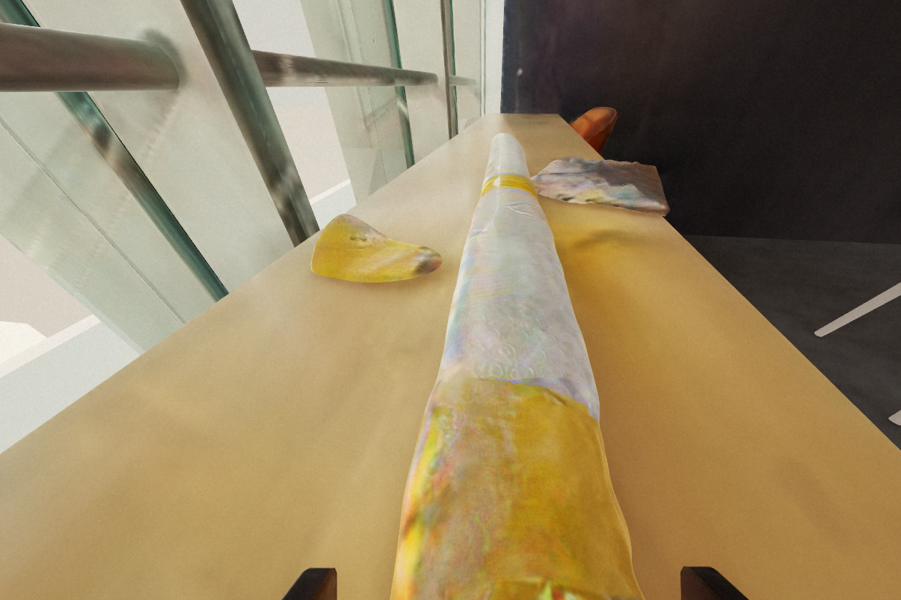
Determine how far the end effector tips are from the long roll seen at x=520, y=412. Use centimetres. 4.2 centimetres.
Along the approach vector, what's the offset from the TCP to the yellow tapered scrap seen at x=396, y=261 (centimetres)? 17.9 centimetres.
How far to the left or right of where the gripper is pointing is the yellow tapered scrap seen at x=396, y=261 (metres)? 0.084 metres to the left.
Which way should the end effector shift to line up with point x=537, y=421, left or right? Right.
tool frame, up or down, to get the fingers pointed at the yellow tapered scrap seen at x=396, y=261 Up.
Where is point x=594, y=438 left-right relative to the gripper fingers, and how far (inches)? 1.1 inches to the right.
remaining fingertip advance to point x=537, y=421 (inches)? 0.4 inches.
